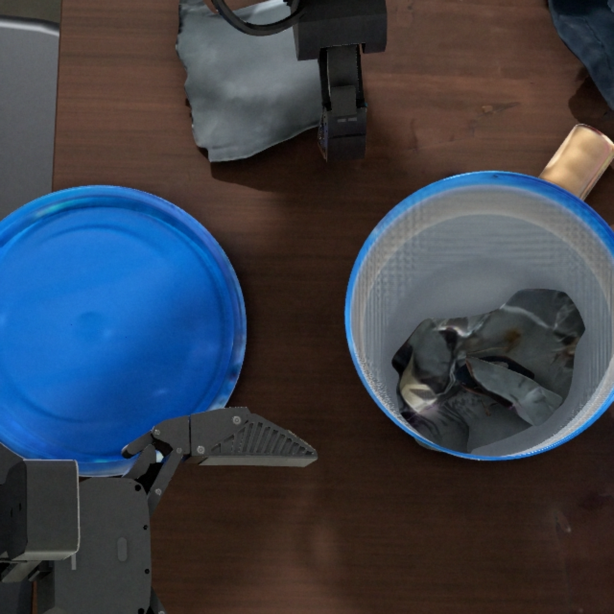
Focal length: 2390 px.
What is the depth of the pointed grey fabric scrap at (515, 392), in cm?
150.6
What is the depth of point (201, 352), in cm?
154.5
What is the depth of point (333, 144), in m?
1.501
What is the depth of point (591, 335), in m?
1.523
